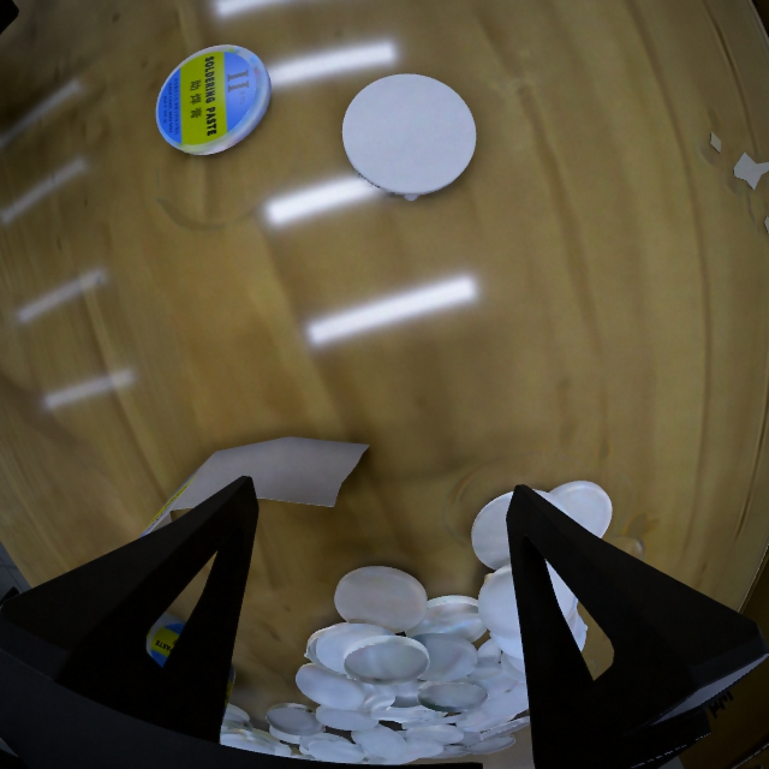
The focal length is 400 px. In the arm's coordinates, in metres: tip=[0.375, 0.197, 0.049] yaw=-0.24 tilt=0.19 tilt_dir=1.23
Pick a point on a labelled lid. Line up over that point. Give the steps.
Labelled lid: pixel (192, 101)
Spot straight below the gripper: (381, 405)
Offset right in the image ≈ -0.087 m
Offset up in the image ≈ 0.139 m
Image right, in the arm's axes = (cos(yaw), sin(yaw)) = (cos(-0.24), sin(-0.24)) = (0.971, -0.238)
Image up, in the arm's axes = (-sin(yaw), cos(yaw)) = (0.238, 0.971)
Move = offset right * image right + offset up * image up = -0.087 * (0.971, -0.238) + 0.139 * (0.238, 0.971) = (-0.051, 0.156) m
Goal = tip + move = (0.375, 0.197) + (-0.051, 0.156) = (0.324, 0.353) m
Distance to move = sqrt((-0.051)^2 + 0.156^2) = 0.164 m
Lined up to begin with (within 0.02 m)? 0.164 >= 0.02, so no
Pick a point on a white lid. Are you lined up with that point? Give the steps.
White lid: pixel (383, 606)
Spot straight below the gripper: (381, 405)
Offset right in the image ≈ 0.004 m
Offset up in the image ≈ -0.123 m
Image right, in the arm's axes = (cos(yaw), sin(yaw)) = (cos(-0.24), sin(-0.24)) = (0.971, -0.238)
Image up, in the arm's axes = (-sin(yaw), cos(yaw)) = (0.238, 0.971)
Move = offset right * image right + offset up * image up = 0.004 * (0.971, -0.238) + (-0.123) * (0.238, 0.971) = (-0.025, -0.120) m
Goal = tip + move = (0.375, 0.197) + (-0.025, -0.120) = (0.350, 0.077) m
Distance to move = sqrt((-0.025)^2 + (-0.120)^2) = 0.123 m
Lined up (within 0.02 m)? 0.123 >= 0.02, so no
